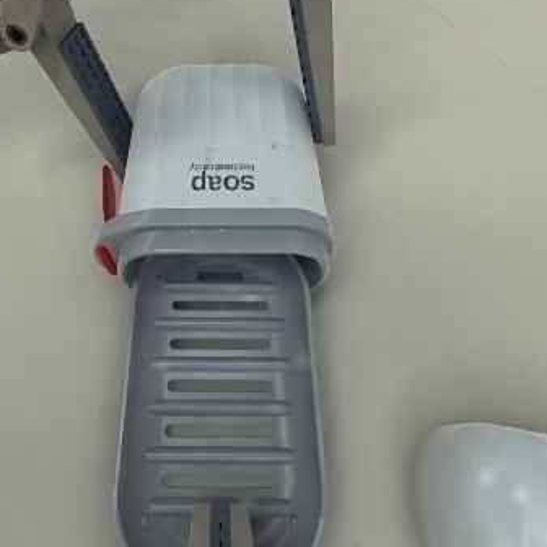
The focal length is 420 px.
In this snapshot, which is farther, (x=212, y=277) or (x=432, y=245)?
(x=432, y=245)

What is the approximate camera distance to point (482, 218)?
0.178m

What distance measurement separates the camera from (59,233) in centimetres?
15.3

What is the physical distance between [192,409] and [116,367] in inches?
1.17

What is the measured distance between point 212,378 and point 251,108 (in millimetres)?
87

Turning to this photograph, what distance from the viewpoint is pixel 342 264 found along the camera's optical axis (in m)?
0.163

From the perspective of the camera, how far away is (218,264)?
0.147 meters

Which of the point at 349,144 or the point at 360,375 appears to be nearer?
the point at 360,375

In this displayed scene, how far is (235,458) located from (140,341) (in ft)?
0.141

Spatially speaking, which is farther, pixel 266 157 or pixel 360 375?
pixel 360 375

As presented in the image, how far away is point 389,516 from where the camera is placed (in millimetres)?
135

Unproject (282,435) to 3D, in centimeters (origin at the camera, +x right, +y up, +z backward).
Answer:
(0.1, -4.6, -13.4)

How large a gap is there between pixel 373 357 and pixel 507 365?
0.142ft

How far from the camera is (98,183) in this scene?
0.536ft

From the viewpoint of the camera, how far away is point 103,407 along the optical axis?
0.438 feet

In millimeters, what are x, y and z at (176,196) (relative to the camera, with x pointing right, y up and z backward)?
(-28, 22, -116)

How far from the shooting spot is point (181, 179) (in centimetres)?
11.9
